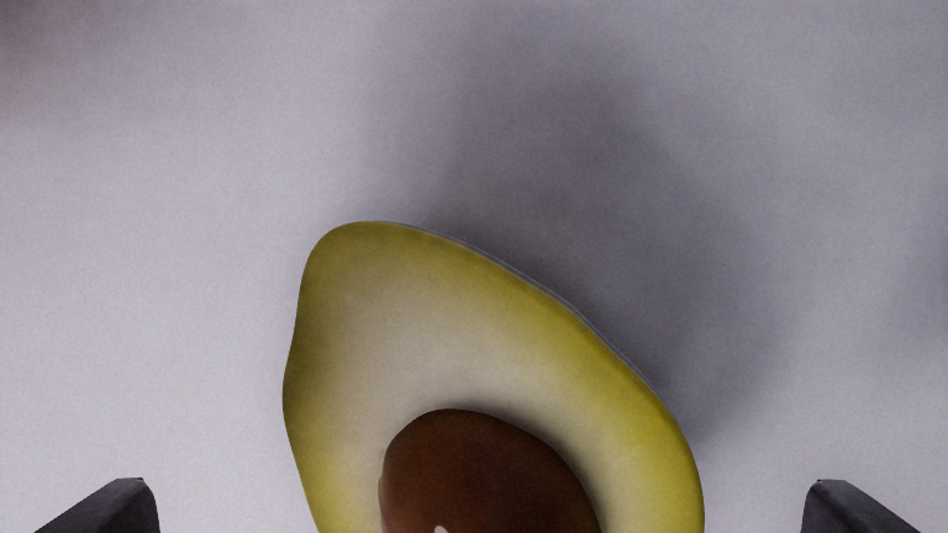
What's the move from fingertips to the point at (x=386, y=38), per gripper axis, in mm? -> Left by 16 mm, up by 68 mm and forward by 44 mm
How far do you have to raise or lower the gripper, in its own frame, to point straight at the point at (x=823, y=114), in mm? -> Up by 57 mm
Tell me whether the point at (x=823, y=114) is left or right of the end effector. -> Right
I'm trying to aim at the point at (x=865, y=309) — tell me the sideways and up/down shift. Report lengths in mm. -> Right by 69 mm and up by 23 mm
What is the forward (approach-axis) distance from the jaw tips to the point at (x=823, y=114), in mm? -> 34 mm
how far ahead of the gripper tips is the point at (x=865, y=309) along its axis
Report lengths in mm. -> 33 mm
